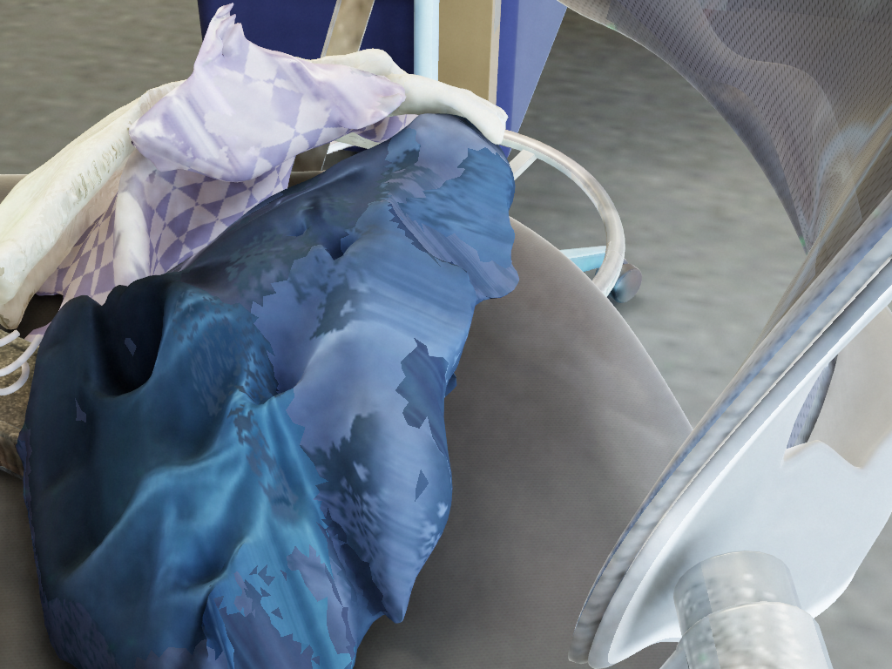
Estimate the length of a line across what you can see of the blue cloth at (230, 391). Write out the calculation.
Real span ≈ 17.3 cm
Opposite edges: (30, 391), (452, 391)
Apparent span = 452 - 30 = 422 px
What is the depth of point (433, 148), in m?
0.539
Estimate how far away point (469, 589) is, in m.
0.475
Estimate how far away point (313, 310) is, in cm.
46.7
